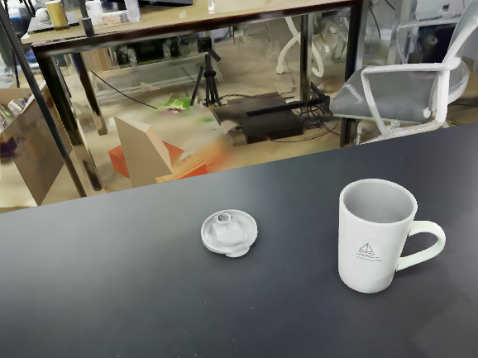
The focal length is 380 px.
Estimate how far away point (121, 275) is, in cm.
55.5
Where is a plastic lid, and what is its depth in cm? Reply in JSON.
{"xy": [223, 226], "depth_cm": 59.9}
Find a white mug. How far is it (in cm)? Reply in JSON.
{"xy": [385, 203], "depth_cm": 48.1}
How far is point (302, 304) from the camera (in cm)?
48.6
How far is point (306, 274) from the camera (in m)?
0.523
